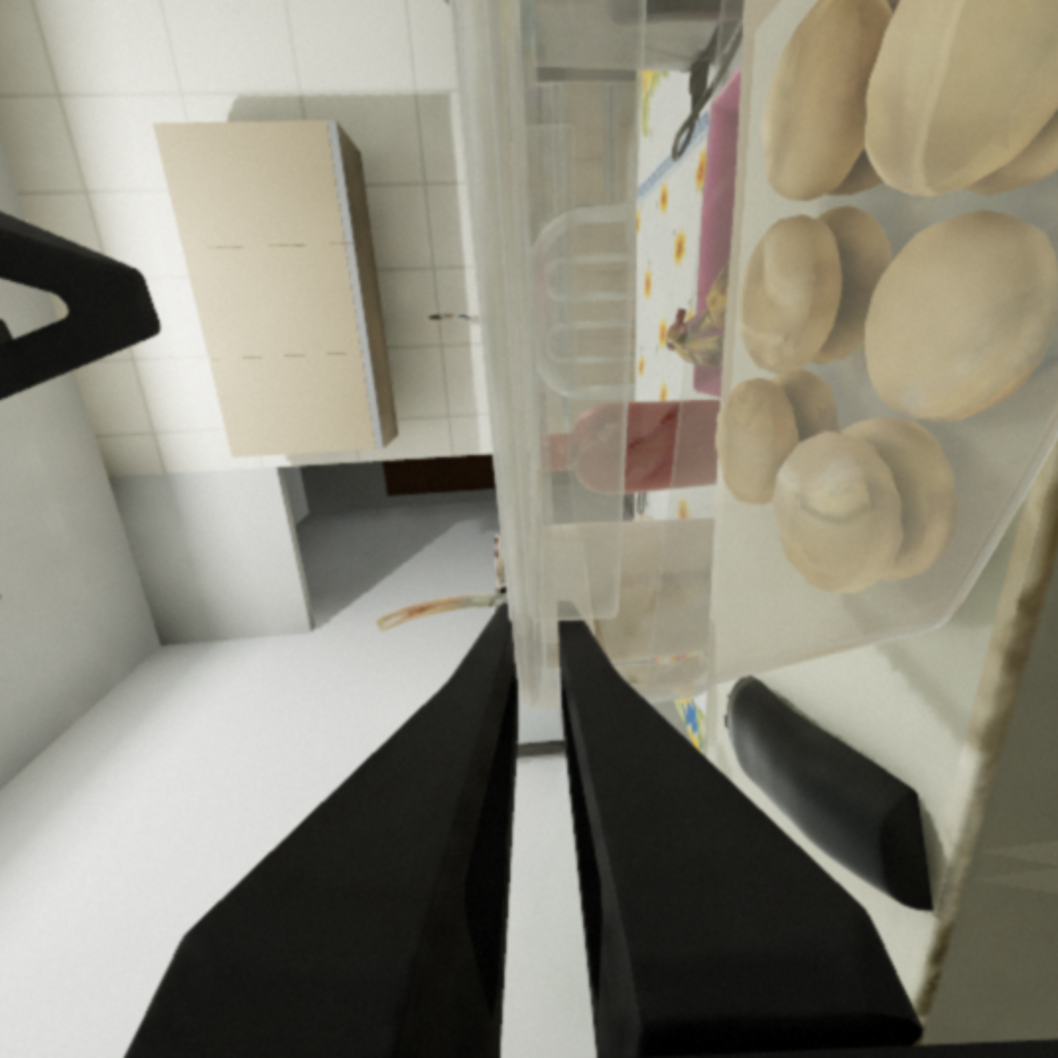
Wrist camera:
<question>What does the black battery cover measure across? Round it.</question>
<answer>roughly 0.03 m</answer>
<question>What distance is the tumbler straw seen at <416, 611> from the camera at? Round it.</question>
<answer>It's roughly 0.36 m from the lens.</answer>
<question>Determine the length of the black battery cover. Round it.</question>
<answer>0.09 m.</answer>
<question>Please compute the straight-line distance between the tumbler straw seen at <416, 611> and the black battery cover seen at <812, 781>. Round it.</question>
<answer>0.27 m or so.</answer>
